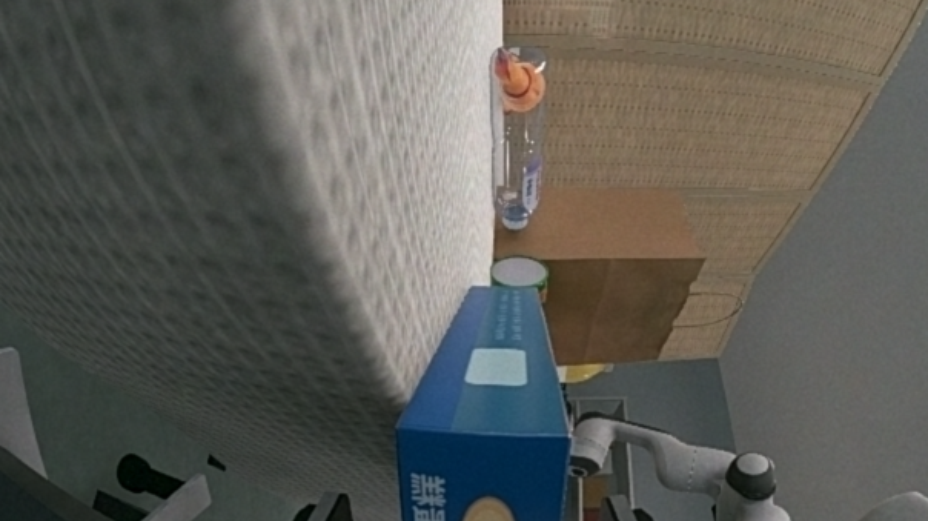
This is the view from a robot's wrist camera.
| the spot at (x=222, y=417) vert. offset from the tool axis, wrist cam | 0.019 m up |
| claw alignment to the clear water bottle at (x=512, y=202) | 0.029 m to the right and 0.102 m up |
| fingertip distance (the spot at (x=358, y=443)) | 0.049 m |
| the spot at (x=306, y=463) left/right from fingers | 0.086 m to the left |
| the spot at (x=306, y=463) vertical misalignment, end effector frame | 0.026 m down |
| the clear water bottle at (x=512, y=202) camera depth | 0.514 m |
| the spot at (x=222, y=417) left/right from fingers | 0.100 m to the left |
